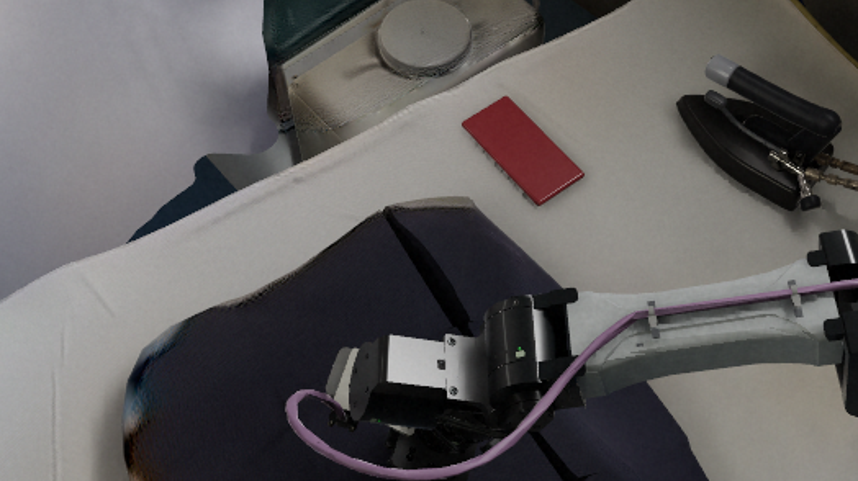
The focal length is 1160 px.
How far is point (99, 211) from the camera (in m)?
1.547
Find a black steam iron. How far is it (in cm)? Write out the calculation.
Pixel: (768, 154)
Edges: (751, 189), (803, 99)
Size in the image = sqrt((803 - 751)^2 + (189 - 99)^2) = 104 px
Real size ≈ 12.5 cm
Distance = focal length * real size / size in the image = 1160 * 12.5 / 104 = 139.4 cm
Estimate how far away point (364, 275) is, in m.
1.148
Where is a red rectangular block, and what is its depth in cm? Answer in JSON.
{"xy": [531, 156], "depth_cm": 137.5}
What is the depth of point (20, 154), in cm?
142.4
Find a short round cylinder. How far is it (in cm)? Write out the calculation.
Pixel: (416, 36)
Edges: (378, 38), (473, 38)
Size in the image = 473 - 378 = 95 px
Real size ≈ 13.1 cm
Distance = focal length * real size / size in the image = 1160 * 13.1 / 95 = 160.0 cm
